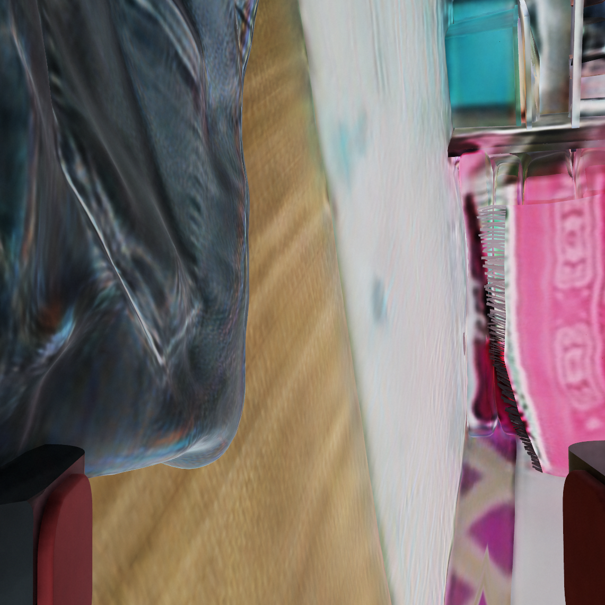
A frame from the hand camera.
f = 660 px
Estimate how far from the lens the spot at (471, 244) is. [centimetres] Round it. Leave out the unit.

169

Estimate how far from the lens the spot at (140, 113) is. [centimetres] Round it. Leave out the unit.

24

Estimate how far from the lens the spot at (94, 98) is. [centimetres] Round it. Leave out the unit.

20

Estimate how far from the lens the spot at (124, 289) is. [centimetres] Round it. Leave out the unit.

17

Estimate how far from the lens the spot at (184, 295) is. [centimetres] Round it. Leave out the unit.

24

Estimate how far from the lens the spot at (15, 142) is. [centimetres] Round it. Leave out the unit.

12

